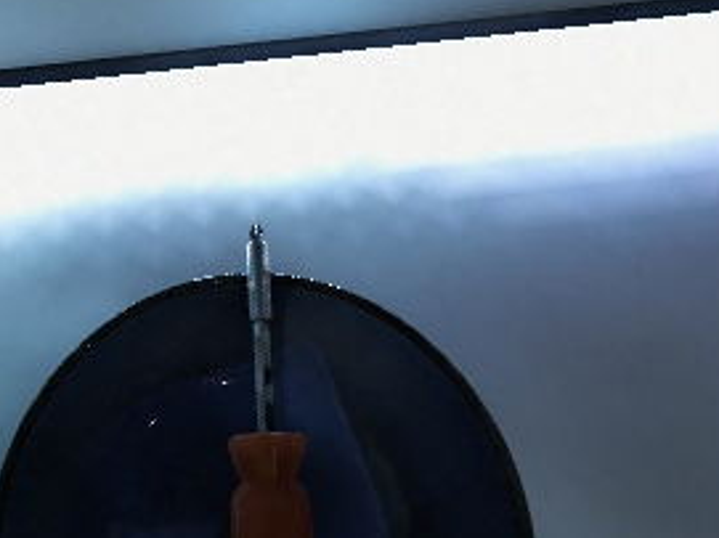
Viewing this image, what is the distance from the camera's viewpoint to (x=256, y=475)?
0.183 m

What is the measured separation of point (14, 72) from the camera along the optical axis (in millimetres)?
311

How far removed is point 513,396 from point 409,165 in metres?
0.172

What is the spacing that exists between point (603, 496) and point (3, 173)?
401mm

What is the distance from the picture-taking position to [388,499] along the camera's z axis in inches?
8.90

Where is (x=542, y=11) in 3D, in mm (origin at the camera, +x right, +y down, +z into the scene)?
(112, -171, 409)

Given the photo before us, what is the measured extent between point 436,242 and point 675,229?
0.480 feet

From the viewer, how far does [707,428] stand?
0.959ft

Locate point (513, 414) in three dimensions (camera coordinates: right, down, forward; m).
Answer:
(0.070, 0.075, 0.279)

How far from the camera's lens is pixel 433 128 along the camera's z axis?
40.9 cm

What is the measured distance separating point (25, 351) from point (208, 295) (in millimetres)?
125

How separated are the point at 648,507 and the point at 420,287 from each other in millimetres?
147

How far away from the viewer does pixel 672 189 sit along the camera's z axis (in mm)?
398

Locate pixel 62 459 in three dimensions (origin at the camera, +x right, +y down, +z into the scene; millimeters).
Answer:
(-121, 77, 184)

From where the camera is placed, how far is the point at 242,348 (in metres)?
0.239

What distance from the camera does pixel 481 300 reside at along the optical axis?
12.59 inches

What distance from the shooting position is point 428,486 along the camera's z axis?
0.721ft
